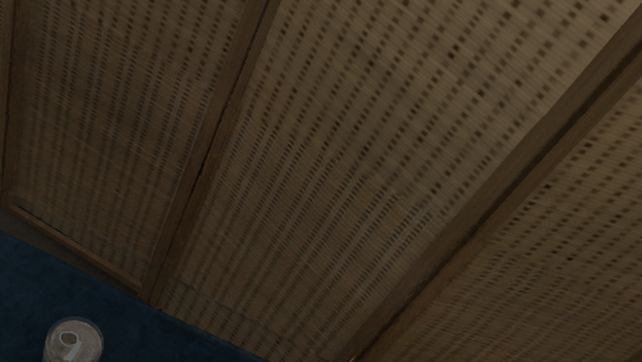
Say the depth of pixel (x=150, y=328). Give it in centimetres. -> 102.6
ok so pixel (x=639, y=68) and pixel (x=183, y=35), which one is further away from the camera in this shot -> pixel (x=183, y=35)
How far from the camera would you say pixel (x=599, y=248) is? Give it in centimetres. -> 122.1
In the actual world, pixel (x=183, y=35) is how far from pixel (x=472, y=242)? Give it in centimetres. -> 63.7
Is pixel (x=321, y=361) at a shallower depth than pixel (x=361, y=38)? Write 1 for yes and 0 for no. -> 0
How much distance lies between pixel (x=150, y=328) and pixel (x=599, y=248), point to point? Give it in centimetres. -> 72.2
